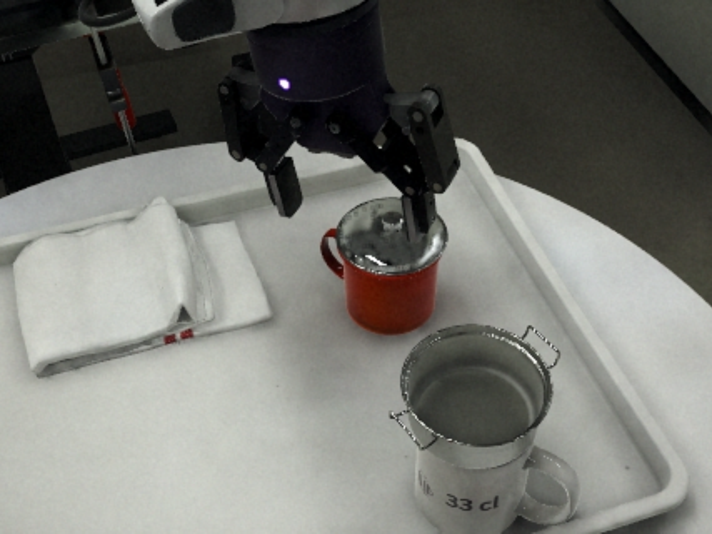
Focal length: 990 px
* **the point at <462, 125> depth value:** 89 inches.
* **nearer item, the white folded cloth near <182, 276> vs the white mug near <477, 501>:** The white mug.
* **nearer item, the red mug near <382, 311> vs the point at <287, 186>:** The point at <287, 186>.
* **the white mug near <477, 501> ↔ the white folded cloth near <182, 276> distance:** 13 inches.
* **less depth (the point at <647, 201> vs the silver pot near <461, 413>):** The silver pot near <461, 413>.
